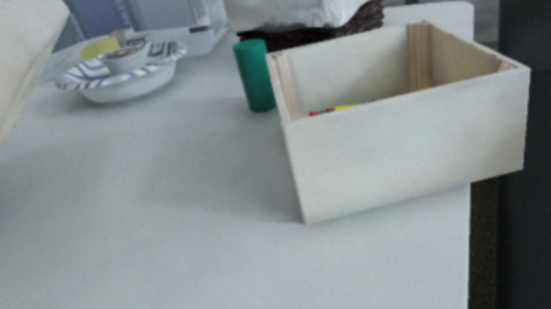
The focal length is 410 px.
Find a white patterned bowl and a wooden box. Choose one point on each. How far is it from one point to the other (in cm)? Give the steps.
White patterned bowl: pixel (130, 85), depth ≈ 45.0 cm
Wooden box: pixel (420, 74), depth ≈ 33.5 cm
Offset in the image plane ≈ 28.9 cm
Depth offset = 45.0 - 33.5 = 11.5 cm
Total distance = sqrt(offset in the image plane^2 + depth offset^2) = sqrt(28.9^2 + 11.5^2) = 31.1 cm
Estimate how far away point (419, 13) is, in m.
0.589
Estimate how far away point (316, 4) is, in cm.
41.5
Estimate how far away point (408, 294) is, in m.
0.178
